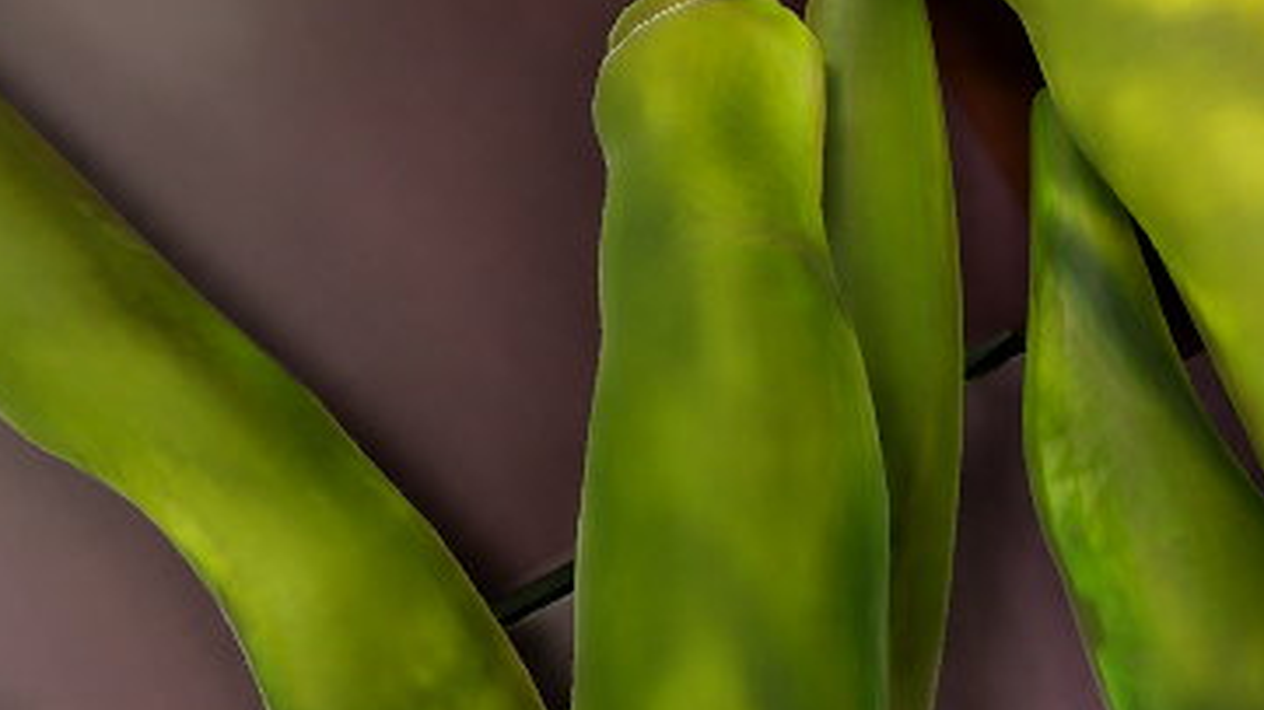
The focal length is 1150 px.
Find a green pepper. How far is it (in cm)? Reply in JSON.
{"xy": [765, 386], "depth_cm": 9.5}
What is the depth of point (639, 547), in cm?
9.8
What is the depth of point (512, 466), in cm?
15.4
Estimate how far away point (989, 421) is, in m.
0.160
